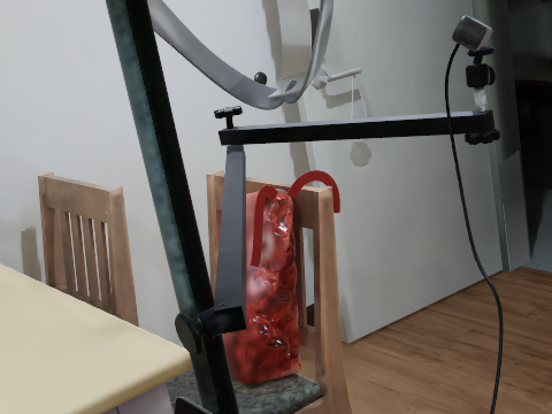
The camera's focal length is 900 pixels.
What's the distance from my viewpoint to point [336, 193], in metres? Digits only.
1.91
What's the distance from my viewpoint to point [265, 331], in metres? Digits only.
1.89
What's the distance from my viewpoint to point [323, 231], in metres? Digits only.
1.87
